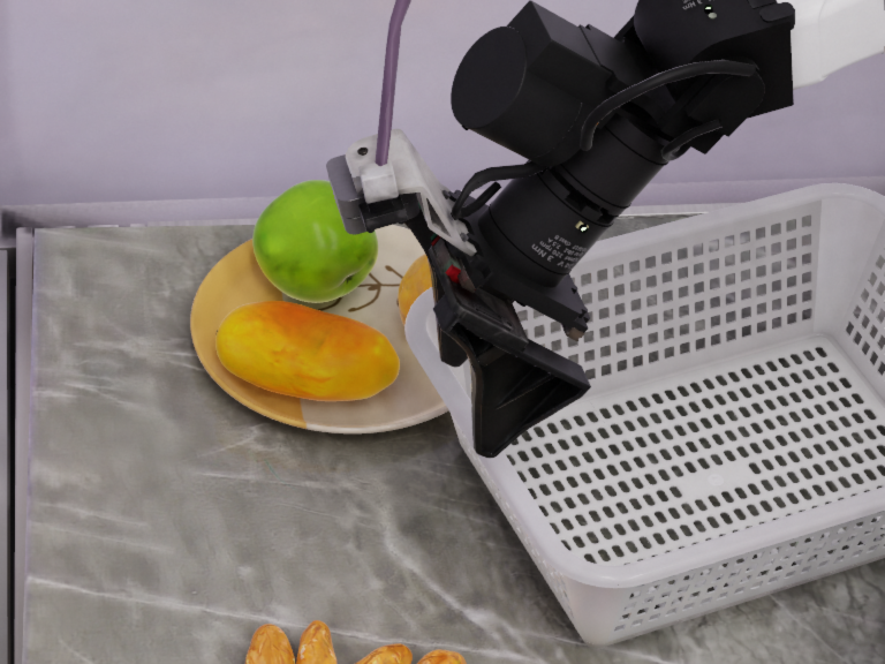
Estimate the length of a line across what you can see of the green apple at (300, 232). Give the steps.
Real size ≈ 8.0 cm
Endpoints: (272, 201), (353, 289)
Apparent size = √((353 − 272)² + (289 − 201)²) = 120 px
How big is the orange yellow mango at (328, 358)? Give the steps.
Real size ≈ 11.9 cm
Endpoints: (216, 330), (397, 375)
Apparent size = √((397 − 216)² + (375 − 330)²) = 187 px
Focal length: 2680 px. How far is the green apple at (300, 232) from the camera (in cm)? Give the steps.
Depth = focal length × real size / apparent size = 2680 × 8.0 / 120 = 178.7 cm
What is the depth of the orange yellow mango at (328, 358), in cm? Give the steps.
Depth = focal length × real size / apparent size = 2680 × 11.9 / 187 = 170.5 cm
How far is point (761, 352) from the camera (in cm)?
178.4
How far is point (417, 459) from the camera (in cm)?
170.2
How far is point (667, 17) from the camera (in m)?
1.39
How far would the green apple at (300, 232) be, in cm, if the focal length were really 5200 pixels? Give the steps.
Depth = focal length × real size / apparent size = 5200 × 8.0 / 120 = 346.7 cm
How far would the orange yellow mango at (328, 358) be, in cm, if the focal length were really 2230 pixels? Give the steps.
Depth = focal length × real size / apparent size = 2230 × 11.9 / 187 = 141.9 cm
